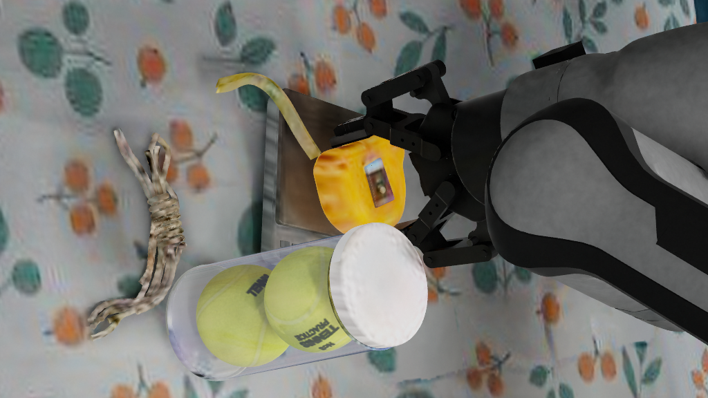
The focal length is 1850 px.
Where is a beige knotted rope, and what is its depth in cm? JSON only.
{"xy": [165, 218], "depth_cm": 120.9}
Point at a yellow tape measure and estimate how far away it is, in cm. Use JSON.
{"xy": [350, 180], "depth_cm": 126.2}
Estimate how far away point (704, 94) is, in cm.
105.8
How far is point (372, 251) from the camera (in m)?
1.12
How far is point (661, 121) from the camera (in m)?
1.08
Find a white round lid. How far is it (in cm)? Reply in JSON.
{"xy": [365, 296], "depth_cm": 111.0}
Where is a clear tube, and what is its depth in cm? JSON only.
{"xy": [222, 300], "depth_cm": 117.3}
